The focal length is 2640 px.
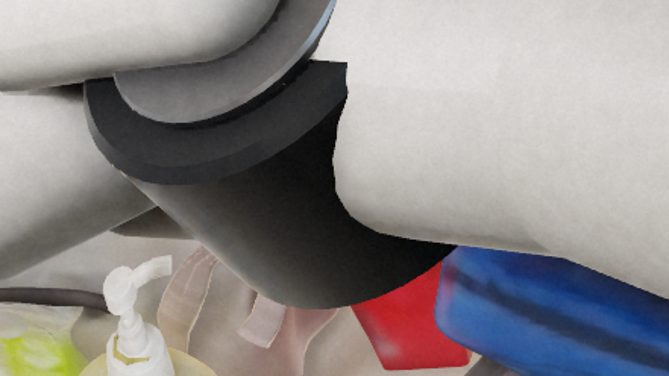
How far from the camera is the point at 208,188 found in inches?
22.56

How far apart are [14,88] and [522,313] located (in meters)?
0.465

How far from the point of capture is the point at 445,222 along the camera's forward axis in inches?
22.13

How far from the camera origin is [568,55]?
52.3 cm

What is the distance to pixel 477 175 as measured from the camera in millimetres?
544

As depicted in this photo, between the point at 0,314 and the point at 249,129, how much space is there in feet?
2.077

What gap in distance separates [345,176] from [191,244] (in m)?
0.624

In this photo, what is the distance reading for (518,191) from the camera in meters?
0.538

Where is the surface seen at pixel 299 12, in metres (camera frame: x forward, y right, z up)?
(0.572, -0.008, 0.038)

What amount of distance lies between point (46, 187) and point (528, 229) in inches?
5.51

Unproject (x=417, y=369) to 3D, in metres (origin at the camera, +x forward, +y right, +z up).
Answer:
(1.276, 0.040, -0.088)

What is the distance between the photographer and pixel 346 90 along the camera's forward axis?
0.561 meters

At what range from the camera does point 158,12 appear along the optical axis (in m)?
0.571

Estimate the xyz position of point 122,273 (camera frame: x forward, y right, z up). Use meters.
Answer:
(1.078, -0.087, -0.035)

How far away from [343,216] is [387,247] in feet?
0.053

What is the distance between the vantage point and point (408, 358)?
127.0 cm

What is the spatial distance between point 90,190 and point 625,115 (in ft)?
0.560

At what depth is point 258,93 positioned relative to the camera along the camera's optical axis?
56.7cm
